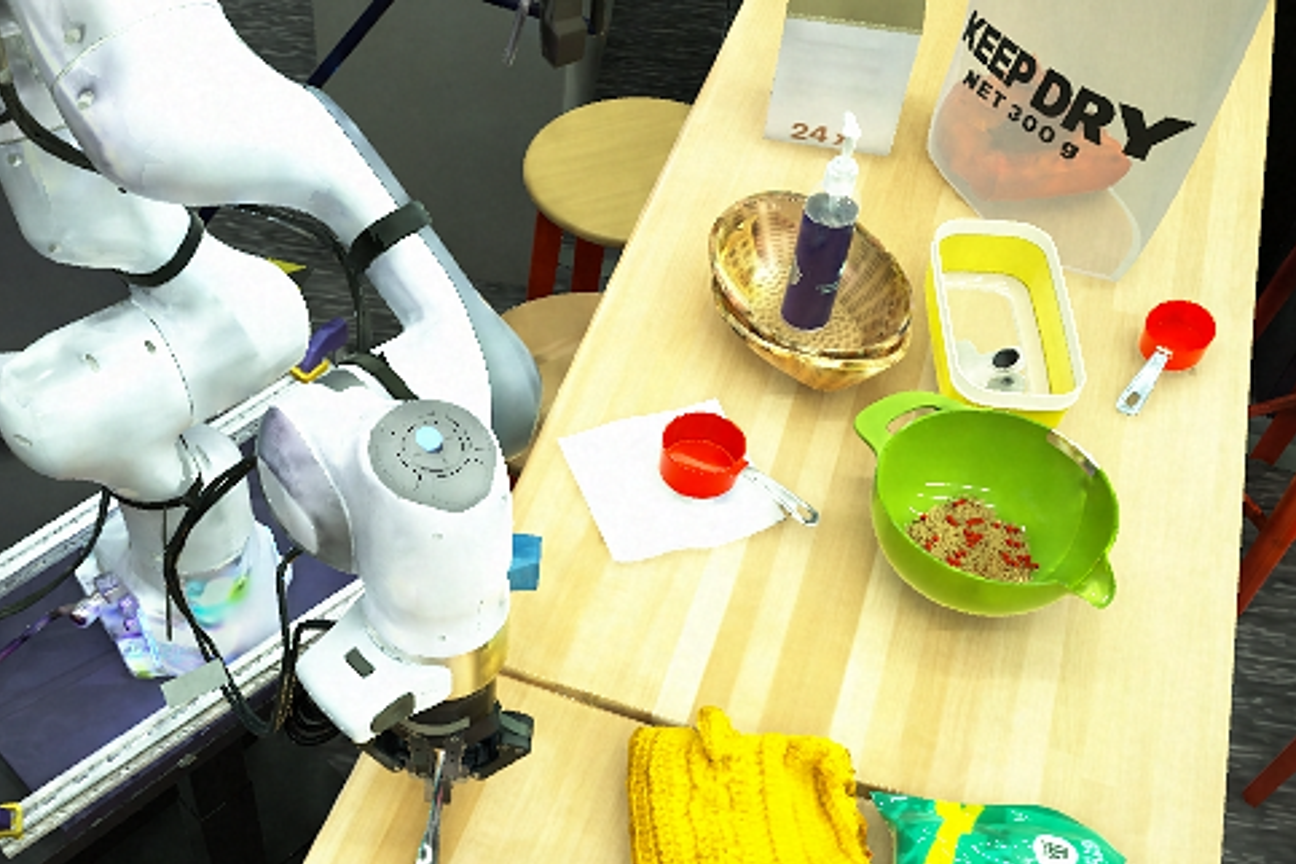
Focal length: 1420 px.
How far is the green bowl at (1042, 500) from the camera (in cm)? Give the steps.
Physical size ≈ 19.4 cm
Edges: (869, 504), (1118, 504)
Size in pixels = 1118 - 869 = 249 px
Depth = focal length × physical size / size in pixels = 1420 × 19.4 / 249 = 110.6 cm
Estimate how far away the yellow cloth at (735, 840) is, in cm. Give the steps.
Physical size ≈ 16.9 cm
Edges: (630, 847), (866, 832)
Size in pixels = √((866 - 630)² + (847 - 832)²) = 236 px
Depth = focal length × physical size / size in pixels = 1420 × 16.9 / 236 = 101.7 cm
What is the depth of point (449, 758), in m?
0.959
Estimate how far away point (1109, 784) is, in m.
1.064
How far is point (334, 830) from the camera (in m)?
1.040
